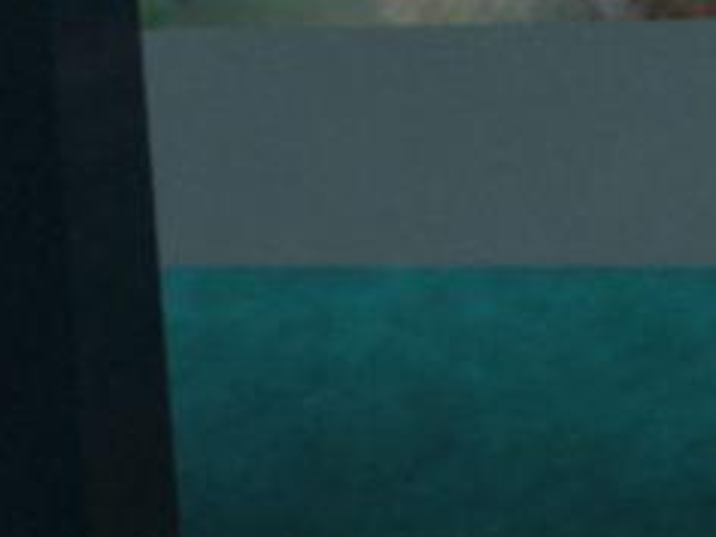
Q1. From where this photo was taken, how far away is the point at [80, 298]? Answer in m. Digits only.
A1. 1.54

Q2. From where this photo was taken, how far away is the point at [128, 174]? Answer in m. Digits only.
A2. 1.58

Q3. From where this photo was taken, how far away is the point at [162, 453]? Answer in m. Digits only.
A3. 1.61

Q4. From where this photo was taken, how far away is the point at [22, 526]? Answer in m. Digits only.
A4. 1.56

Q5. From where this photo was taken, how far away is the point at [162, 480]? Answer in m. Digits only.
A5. 1.61

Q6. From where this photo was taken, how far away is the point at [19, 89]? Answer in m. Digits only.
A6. 1.53

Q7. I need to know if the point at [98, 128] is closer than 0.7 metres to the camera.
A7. no

